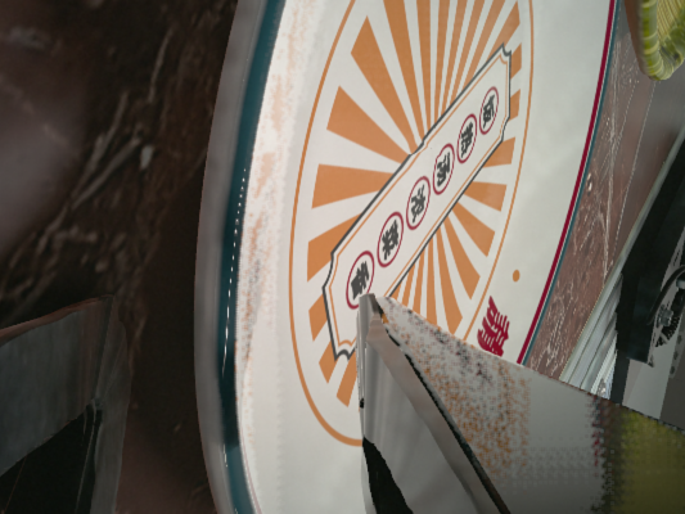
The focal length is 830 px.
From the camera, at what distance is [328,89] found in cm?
12.5

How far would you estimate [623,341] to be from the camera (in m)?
0.528

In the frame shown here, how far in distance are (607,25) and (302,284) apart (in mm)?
134

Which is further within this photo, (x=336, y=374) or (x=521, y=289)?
(x=521, y=289)

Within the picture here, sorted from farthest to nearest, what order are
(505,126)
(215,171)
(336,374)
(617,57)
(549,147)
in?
(617,57) → (549,147) → (505,126) → (336,374) → (215,171)

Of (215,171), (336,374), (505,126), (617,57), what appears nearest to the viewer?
(215,171)

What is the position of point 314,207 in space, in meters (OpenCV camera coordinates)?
(-0.004, -0.008, 0.131)

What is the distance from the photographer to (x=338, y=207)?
0.139m

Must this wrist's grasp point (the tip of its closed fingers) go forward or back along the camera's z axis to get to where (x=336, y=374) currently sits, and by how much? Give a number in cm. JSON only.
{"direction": "forward", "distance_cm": 4.4}

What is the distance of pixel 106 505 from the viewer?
3.86 inches

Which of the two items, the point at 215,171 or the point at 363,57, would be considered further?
the point at 363,57

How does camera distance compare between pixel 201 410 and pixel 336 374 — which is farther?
pixel 336 374

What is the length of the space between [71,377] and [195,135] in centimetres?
4.2

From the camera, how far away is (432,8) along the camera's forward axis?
0.153 meters

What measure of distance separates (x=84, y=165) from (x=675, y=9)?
30.9 centimetres

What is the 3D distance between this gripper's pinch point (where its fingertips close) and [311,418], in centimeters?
3.9

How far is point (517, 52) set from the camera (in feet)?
0.654

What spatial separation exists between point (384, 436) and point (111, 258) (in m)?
0.050

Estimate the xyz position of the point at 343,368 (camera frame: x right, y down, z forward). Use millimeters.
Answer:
(0, 21, 156)

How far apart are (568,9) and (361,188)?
0.321 ft

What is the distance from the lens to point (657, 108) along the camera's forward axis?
462 millimetres

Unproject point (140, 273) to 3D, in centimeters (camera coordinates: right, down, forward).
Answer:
(-2.7, 0.2, 11.0)

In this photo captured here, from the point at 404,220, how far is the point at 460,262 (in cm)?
4.1

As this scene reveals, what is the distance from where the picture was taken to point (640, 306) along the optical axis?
0.495 metres

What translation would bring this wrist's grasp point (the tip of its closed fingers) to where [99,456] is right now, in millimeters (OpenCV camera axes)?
(-16, 11, -12)

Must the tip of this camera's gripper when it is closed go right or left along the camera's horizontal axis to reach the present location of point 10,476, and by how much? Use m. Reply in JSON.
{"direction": "left", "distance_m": 0.027}

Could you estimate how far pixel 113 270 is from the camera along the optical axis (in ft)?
0.347
